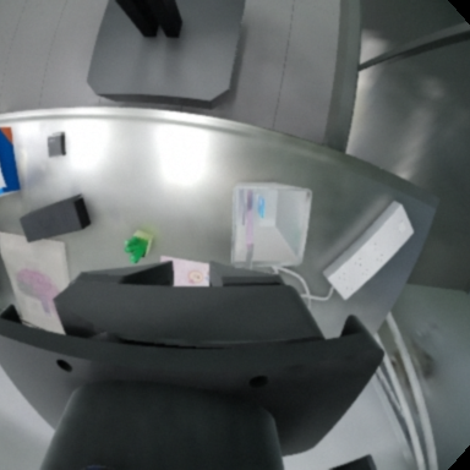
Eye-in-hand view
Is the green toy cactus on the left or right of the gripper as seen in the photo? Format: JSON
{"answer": "left"}
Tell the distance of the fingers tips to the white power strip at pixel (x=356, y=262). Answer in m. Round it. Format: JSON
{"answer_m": 0.35}
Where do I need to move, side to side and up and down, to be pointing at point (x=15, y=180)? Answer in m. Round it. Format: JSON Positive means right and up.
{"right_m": -0.37, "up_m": 0.06}
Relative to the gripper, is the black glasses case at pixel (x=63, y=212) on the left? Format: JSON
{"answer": true}
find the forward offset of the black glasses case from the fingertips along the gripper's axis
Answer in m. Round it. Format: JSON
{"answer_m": 0.21}
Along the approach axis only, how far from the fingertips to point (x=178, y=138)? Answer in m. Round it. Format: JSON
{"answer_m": 0.22}
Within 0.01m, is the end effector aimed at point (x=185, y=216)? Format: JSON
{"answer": false}
